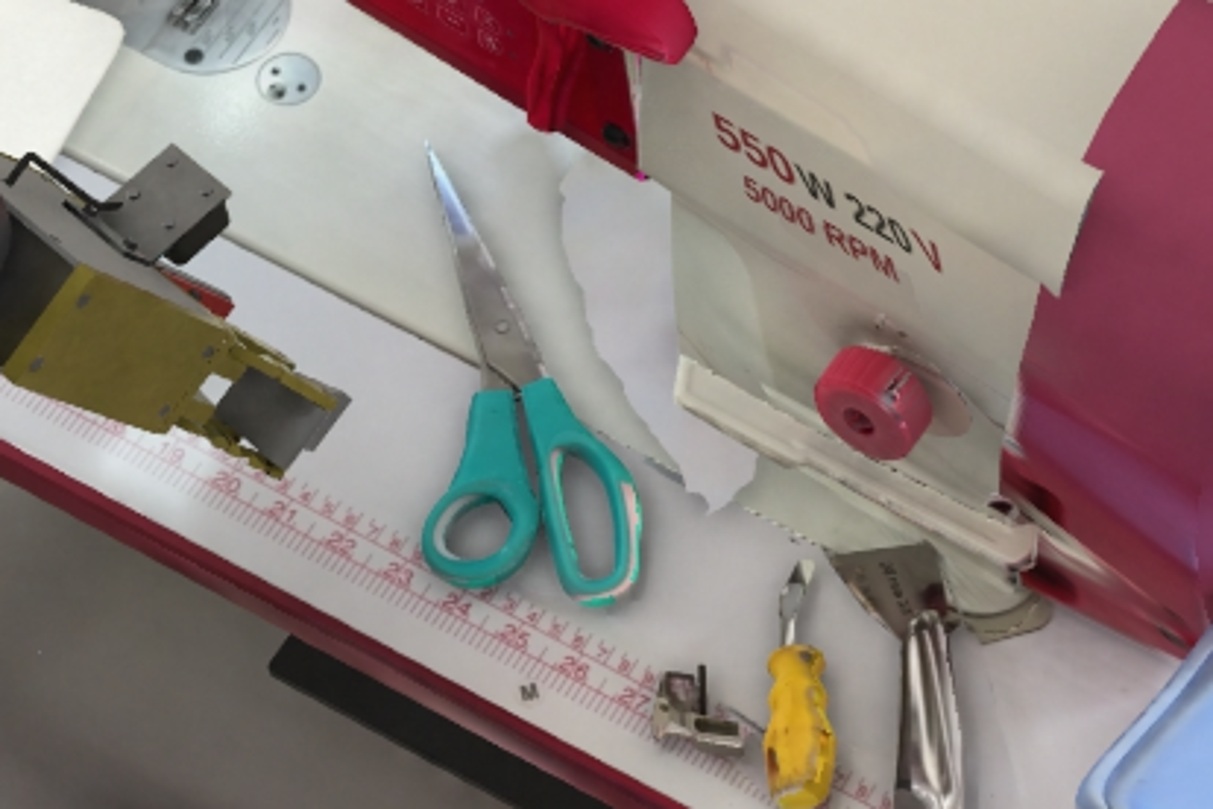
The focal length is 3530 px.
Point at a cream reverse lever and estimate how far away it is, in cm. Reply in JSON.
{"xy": [889, 490], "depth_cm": 124.1}
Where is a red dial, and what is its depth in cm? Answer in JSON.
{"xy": [874, 420], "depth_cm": 120.1}
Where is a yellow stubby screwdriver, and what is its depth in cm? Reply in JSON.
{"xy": [789, 728], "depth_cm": 125.2}
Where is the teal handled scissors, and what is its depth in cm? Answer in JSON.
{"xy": [496, 470], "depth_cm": 131.2}
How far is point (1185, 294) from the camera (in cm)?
109.5
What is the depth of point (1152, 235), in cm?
109.1
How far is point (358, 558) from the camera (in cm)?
130.7
